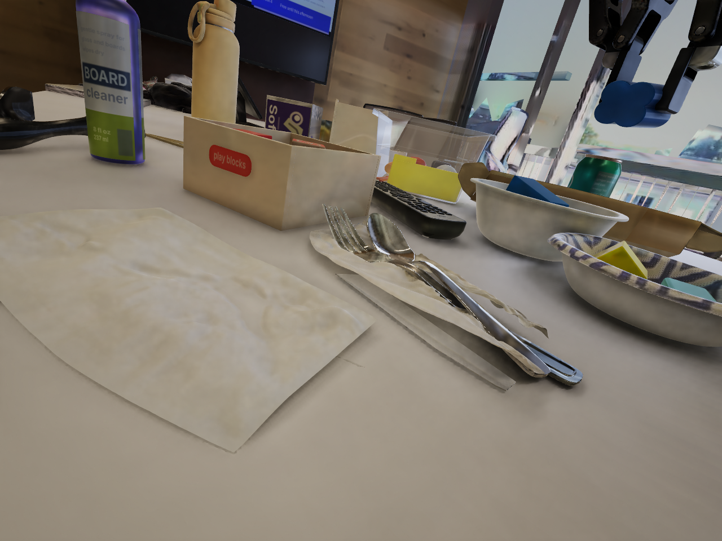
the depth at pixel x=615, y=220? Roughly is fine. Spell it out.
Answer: thirty centimetres
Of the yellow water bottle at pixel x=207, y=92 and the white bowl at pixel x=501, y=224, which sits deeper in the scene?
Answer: the yellow water bottle
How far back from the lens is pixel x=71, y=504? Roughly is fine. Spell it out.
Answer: seven centimetres
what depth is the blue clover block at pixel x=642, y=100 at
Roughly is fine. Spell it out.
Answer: twenty-four centimetres
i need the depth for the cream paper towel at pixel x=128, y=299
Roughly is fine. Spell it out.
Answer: thirteen centimetres
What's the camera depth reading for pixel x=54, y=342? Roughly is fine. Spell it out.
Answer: eleven centimetres
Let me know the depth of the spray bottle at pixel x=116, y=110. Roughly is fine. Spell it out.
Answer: thirty-three centimetres
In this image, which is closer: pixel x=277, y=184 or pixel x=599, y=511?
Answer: pixel x=599, y=511
